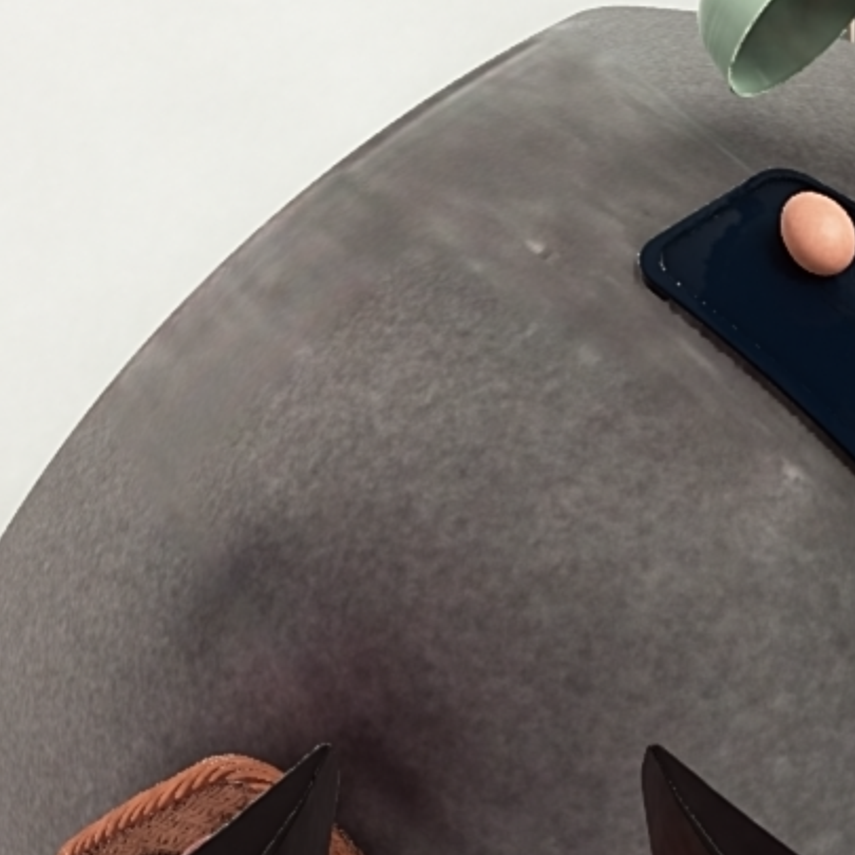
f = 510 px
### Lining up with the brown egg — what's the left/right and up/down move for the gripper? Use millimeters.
170 millimeters to the right, 116 millimeters up

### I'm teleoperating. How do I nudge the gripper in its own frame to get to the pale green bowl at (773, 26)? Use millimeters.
196 millimeters to the right, 290 millimeters up, 225 millimeters forward

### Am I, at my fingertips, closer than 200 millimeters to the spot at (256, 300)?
no

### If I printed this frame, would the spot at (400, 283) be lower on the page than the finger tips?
no

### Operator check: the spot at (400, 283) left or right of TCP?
left

